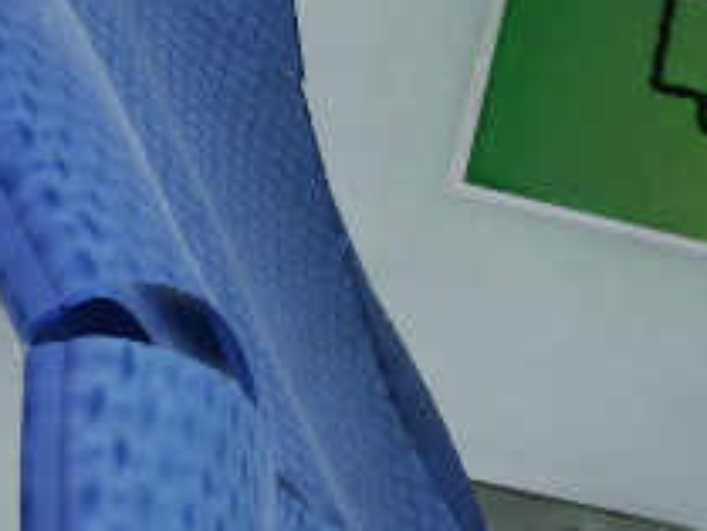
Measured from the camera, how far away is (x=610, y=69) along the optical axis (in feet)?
2.433

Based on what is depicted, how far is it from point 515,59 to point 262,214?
0.493 m

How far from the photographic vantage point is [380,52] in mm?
736

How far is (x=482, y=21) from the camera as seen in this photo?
745mm

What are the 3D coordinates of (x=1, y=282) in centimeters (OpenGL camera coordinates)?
(-2.7, -0.1, -15.9)

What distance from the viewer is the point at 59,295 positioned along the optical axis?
0.156m

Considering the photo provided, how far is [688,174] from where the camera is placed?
0.729 meters

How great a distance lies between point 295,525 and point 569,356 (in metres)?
0.514

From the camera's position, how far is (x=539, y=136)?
2.391 ft

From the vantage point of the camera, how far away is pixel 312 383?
0.237m

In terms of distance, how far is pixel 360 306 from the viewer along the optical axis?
0.274 metres

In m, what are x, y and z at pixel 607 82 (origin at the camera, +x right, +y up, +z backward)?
(0.087, 0.063, -0.739)

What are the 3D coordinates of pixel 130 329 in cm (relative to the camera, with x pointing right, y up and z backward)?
(-2.1, -0.6, -19.7)

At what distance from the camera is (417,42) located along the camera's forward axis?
739mm

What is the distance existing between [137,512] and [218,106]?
0.116 m

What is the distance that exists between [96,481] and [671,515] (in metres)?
0.551
